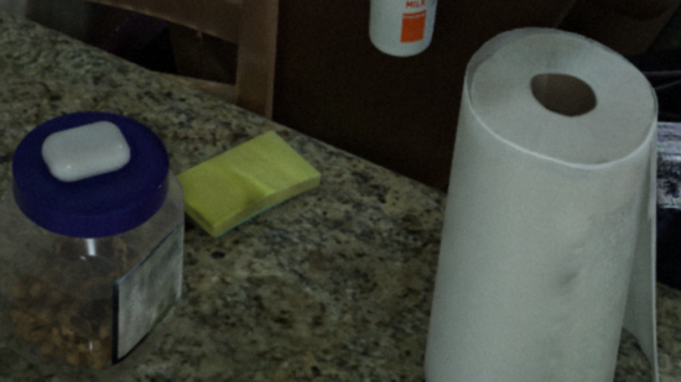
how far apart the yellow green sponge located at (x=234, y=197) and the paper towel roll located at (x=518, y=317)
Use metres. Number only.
0.32
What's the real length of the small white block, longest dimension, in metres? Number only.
0.06
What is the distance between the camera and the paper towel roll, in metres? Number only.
1.63
